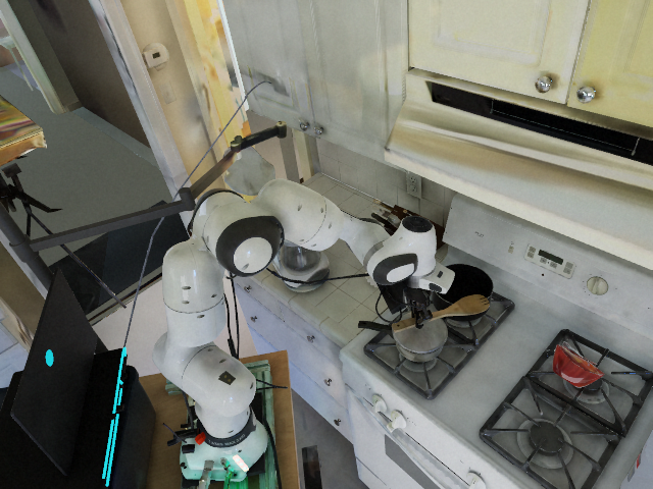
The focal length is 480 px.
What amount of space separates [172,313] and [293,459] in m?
0.587

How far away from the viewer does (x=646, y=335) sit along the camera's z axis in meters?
1.255

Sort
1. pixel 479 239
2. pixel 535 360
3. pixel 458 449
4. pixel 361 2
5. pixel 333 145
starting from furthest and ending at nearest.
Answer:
1. pixel 333 145
2. pixel 479 239
3. pixel 535 360
4. pixel 458 449
5. pixel 361 2

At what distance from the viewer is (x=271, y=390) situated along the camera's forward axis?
135.4 centimetres

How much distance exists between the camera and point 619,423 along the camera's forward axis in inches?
46.90

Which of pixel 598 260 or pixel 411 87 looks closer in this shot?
pixel 411 87

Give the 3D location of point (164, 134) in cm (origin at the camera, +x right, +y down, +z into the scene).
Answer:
(-89.2, -60.5, 262.4)

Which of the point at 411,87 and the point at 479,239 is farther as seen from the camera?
the point at 479,239

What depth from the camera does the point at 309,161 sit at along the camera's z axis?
223.1cm

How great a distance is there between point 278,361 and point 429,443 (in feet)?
1.607

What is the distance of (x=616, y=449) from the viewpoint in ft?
3.820

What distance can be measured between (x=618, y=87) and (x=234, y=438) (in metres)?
1.044

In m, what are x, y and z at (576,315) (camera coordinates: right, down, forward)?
(0.758, 0.214, 1.438)

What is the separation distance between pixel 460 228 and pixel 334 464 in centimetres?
124.7

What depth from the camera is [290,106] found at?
5.134 ft

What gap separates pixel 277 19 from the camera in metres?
1.378

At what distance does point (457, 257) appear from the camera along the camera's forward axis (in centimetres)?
169.5

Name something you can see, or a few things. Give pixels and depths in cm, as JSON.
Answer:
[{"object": "wooden utensil", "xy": [473, 307], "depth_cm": 132.5}, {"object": "stove grate", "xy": [528, 385], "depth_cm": 129.5}, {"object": "counter drawer", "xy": [327, 381], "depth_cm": 179.6}]
